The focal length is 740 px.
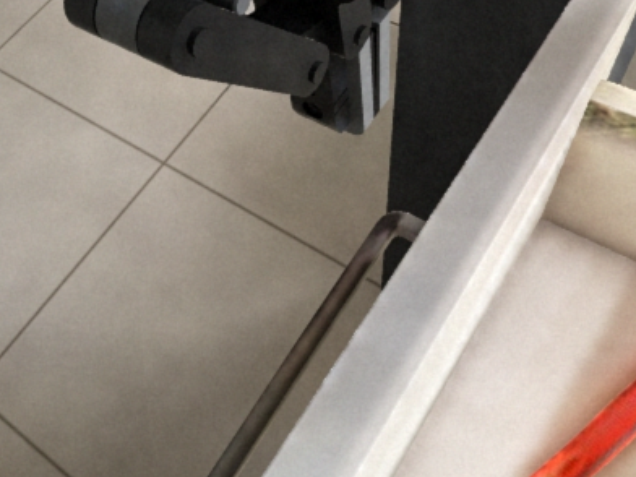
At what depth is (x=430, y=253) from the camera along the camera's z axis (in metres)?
0.223

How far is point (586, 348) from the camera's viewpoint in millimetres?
341

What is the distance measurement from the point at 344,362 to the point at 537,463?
145 mm

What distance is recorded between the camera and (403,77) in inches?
24.50

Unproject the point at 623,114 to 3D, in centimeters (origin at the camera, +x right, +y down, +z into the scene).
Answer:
(11.1, -4.7, 29.1)

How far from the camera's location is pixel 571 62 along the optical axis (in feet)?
0.831

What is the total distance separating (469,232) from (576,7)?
0.322 ft

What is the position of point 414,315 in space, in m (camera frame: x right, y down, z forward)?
(0.025, 0.020, 0.214)

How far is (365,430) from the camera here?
7.87 inches

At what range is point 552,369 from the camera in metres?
0.337

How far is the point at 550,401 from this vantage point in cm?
33.0

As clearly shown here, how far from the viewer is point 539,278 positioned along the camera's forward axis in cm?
35.6

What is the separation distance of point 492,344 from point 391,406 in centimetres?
15.0

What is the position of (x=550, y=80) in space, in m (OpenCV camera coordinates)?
(0.074, -0.052, 0.250)

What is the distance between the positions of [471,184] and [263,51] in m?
0.115

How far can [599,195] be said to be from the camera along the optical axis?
1.103 ft
